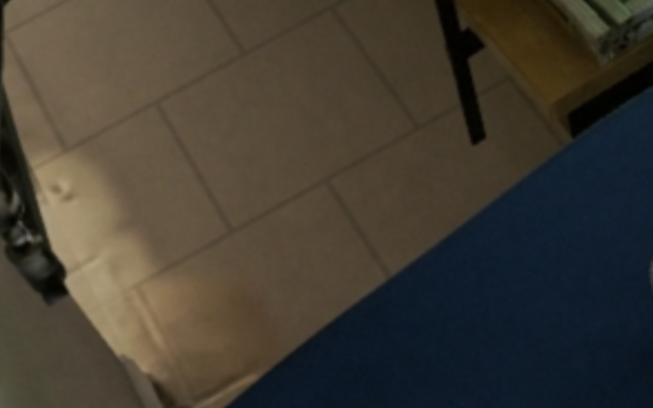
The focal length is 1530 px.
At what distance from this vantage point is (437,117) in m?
2.296

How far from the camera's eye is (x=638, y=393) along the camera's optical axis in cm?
97.7

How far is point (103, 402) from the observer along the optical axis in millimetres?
1643

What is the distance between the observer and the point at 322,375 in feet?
3.432

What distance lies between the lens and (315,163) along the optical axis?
90.63 inches

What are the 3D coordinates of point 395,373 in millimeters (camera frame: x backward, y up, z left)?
(-1032, -115, -47)

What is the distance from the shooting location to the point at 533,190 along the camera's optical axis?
3.594 feet

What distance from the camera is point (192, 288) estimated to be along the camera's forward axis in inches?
87.76

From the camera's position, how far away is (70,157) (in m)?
2.423

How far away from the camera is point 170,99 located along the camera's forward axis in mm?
2441

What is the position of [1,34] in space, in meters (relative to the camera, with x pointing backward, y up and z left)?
(-0.791, 0.085, 0.164)
